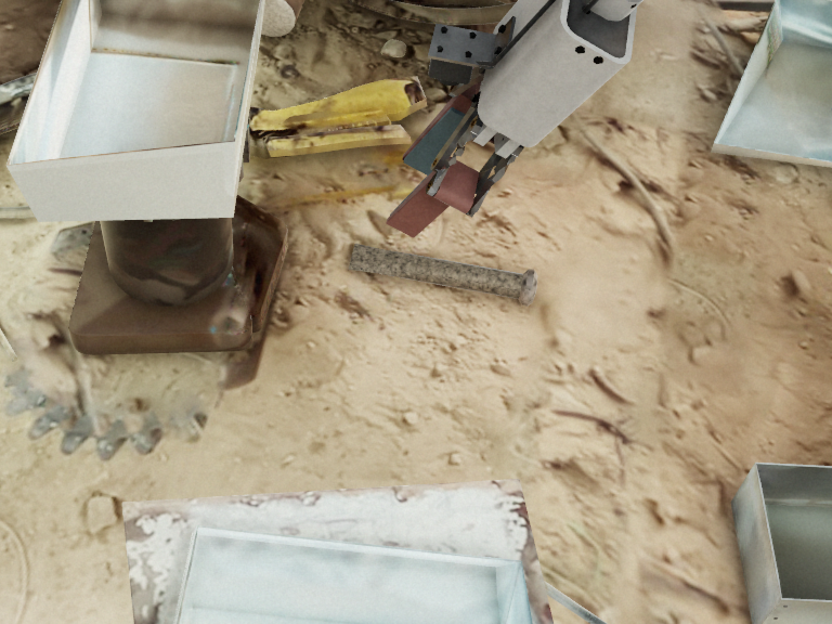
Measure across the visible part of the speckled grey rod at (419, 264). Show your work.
True size ~ 13.1 cm
Edge pixels: (353, 250), (537, 289)
Apparent size = sqrt((537 - 353)**2 + (289 - 250)**2) = 188 px
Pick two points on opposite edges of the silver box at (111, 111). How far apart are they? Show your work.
True size ~ 12.0 cm
Edge pixels: (23, 111), (248, 111)
Apparent size = 248 - 23 = 225 px
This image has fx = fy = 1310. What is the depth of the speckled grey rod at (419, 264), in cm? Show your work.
Depth = focal length * true size / apparent size = 1310 * 13.1 / 188 = 91.3 cm
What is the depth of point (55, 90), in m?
0.740
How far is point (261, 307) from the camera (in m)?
0.879
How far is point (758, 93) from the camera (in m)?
1.043
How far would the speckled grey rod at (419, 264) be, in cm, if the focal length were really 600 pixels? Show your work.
Depth = focal length * true size / apparent size = 600 * 13.1 / 188 = 41.8 cm
